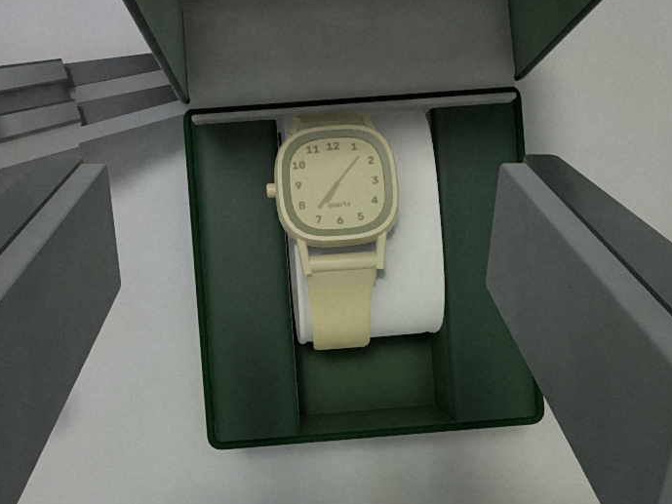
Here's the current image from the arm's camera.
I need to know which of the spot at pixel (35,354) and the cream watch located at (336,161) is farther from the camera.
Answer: the cream watch located at (336,161)
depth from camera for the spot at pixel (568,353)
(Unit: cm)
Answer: roughly 6.8cm
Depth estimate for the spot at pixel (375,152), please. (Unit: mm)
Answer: roughly 200mm
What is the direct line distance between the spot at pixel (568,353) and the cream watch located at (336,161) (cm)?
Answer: roughly 13.7cm
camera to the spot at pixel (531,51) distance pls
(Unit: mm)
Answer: roughly 203mm
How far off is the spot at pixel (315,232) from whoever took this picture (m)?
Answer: roughly 0.194m
